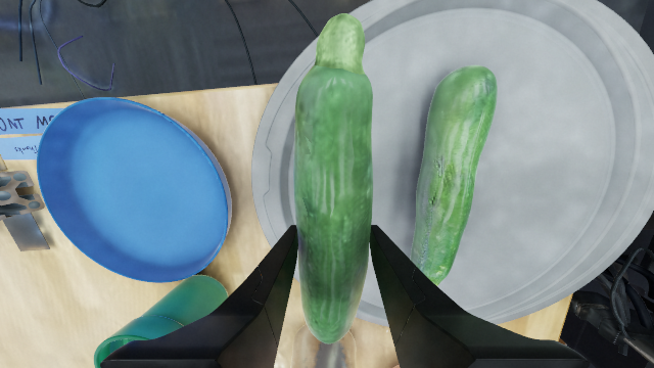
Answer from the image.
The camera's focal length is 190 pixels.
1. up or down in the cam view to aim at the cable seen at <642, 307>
down
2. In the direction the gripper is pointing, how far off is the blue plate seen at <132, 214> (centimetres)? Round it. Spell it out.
seven centimetres
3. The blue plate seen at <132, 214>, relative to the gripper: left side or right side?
left
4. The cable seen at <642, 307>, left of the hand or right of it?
right
